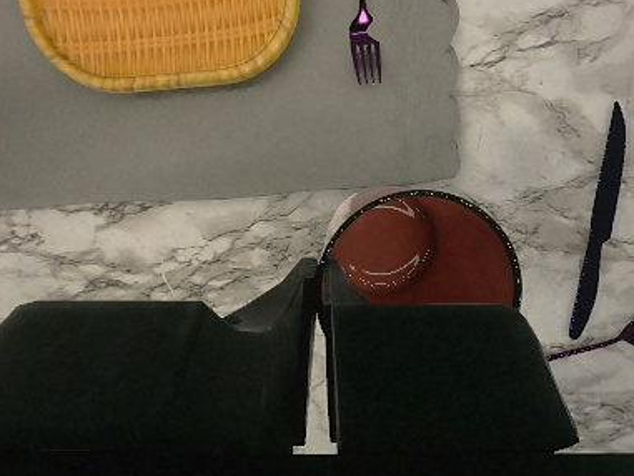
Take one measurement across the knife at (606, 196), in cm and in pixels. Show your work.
Physical size ≈ 20.6 cm
Edge pixels: (578, 337), (623, 113)
Apparent size = √((623 − 578)² + (337 − 113)²) = 228 px
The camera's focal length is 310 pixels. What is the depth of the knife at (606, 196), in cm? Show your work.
Depth = focal length × physical size / apparent size = 310 × 20.6 / 228 = 28.0 cm
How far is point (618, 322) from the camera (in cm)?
30.2
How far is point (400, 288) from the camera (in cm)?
25.1
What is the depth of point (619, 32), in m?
0.260
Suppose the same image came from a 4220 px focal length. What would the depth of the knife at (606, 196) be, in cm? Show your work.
Depth = focal length × physical size / apparent size = 4220 × 20.6 / 228 = 381.3 cm
